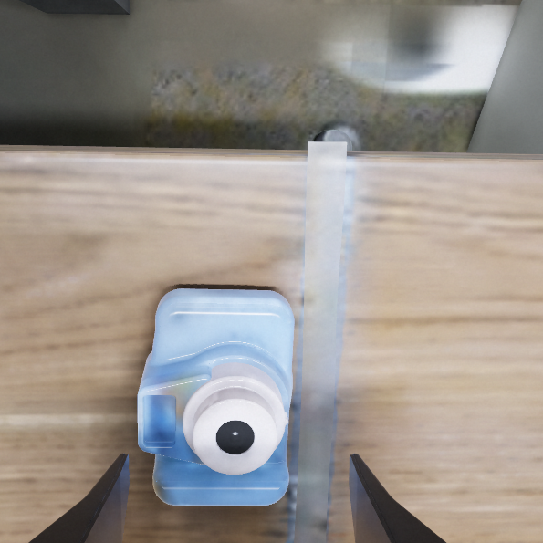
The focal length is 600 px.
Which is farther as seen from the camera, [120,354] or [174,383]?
[120,354]

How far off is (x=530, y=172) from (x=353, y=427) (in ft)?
0.417

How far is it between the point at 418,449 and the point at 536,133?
766 mm

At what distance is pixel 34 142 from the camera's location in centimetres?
105.0

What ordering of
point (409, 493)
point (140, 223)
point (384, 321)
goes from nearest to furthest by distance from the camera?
point (140, 223) < point (384, 321) < point (409, 493)

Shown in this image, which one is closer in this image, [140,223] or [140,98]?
[140,223]

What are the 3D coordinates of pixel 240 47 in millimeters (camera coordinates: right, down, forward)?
(-54, -390, 1036)

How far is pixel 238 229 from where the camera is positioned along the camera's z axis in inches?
9.26

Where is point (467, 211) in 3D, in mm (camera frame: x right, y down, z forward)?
(77, -24, 241)

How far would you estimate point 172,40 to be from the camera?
1.022 metres

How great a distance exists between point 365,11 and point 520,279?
91.0cm

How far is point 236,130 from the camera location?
1076mm

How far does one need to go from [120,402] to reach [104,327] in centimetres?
3.4

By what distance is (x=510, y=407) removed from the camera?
10.56 inches

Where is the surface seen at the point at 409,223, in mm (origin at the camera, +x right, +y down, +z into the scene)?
(54, -19, 241)

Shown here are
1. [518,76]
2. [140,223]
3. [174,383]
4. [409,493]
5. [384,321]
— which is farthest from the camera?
[518,76]

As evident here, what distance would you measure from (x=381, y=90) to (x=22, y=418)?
0.963 m

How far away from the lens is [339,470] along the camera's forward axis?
270 mm

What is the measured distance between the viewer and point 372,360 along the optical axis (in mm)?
256

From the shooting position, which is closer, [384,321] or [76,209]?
[76,209]

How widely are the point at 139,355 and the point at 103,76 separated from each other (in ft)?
2.951

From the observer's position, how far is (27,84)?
1021 millimetres

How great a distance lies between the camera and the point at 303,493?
10.69 inches
